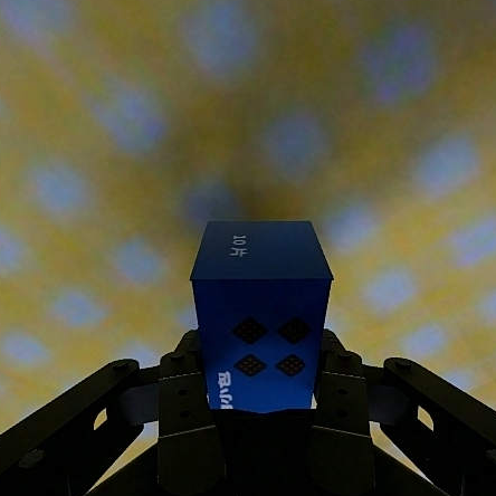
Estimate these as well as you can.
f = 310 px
### I want to point straight at the point at (221, 118). In my camera view, up or down?
Up.

### How far laterally do the gripper fingers have to travel to be aligned with the point at (422, 124), in millimetres?
81 mm to the right.

### I need the approach-axis distance from the fingertips to the point at (422, 124). (in millimetres)
About 19 mm.

### L/R offset to the point at (221, 118) from the tips, in millimetres?
18 mm to the left.

### In the direction the fingers point, how far is the point at (221, 118) ahead of the jaws, in millimetres?
About 16 mm.

